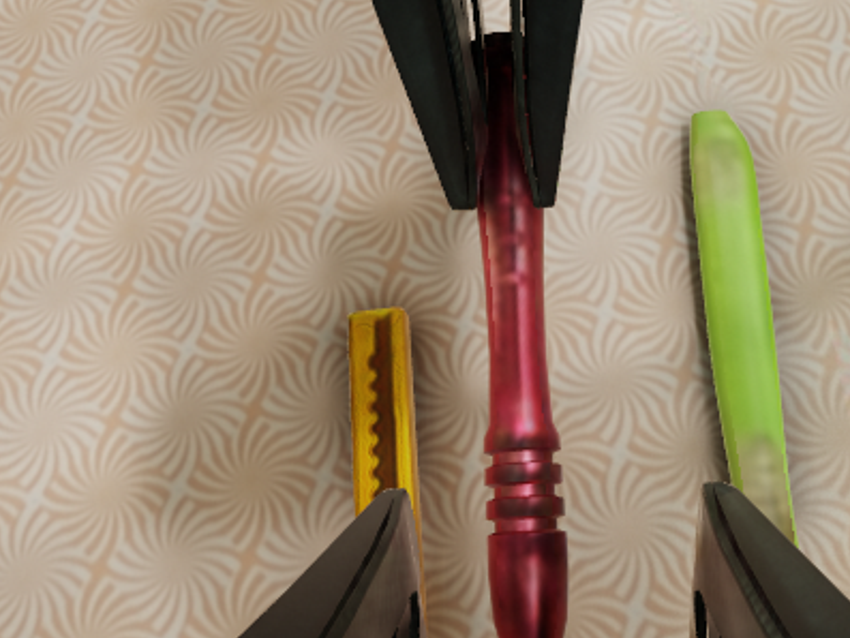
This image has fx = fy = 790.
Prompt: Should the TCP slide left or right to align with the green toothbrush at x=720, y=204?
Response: right

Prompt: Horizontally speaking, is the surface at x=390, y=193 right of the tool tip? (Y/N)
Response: N

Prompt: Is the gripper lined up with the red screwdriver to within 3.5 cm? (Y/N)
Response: Y

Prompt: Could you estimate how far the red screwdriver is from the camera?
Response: about 11.4 cm

